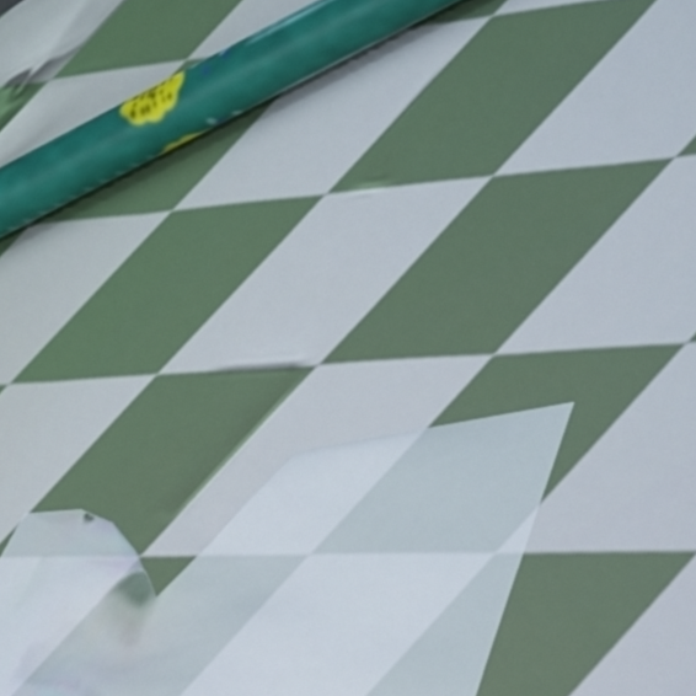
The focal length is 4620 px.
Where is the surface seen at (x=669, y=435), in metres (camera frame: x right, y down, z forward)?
(0.037, 0.010, 0.528)

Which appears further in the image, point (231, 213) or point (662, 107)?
point (231, 213)

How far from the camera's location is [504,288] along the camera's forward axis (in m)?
0.574

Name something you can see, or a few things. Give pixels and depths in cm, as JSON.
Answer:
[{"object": "clear plastic bag", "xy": [335, 648], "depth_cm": 53.1}]

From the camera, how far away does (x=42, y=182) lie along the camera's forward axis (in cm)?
66.3

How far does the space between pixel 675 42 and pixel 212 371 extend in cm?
7.5

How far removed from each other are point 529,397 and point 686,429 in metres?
0.031

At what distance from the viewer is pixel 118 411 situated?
616 millimetres

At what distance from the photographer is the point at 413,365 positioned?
1.886 ft

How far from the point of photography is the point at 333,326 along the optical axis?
595 millimetres

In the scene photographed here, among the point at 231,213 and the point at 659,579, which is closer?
the point at 659,579

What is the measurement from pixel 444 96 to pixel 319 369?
0.050 m

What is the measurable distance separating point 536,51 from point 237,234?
0.050 metres

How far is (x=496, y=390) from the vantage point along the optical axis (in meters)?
0.558

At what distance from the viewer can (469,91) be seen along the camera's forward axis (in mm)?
616

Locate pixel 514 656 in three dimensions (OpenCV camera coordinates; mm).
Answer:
(19, 34, 517)

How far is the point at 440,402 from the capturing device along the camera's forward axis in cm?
56.5

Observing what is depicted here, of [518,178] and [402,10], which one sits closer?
[518,178]
